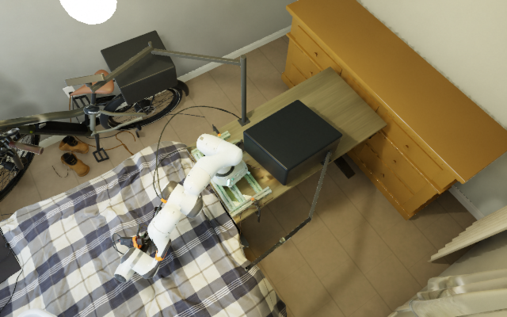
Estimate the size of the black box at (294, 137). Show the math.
True span ≈ 47.7 cm
Edge pixels: (258, 162), (323, 118)
Apparent span = √((323 − 258)² + (162 − 118)²) = 78 px
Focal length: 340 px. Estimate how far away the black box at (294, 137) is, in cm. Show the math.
Depth = focal length × true span ÷ apparent span = 340 × 47.7 ÷ 78 = 207.9 cm
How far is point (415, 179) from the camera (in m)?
2.452
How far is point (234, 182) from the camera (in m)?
2.083
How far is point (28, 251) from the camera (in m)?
1.954
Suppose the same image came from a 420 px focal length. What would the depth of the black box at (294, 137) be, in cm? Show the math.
Depth = focal length × true span ÷ apparent span = 420 × 47.7 ÷ 78 = 256.8 cm
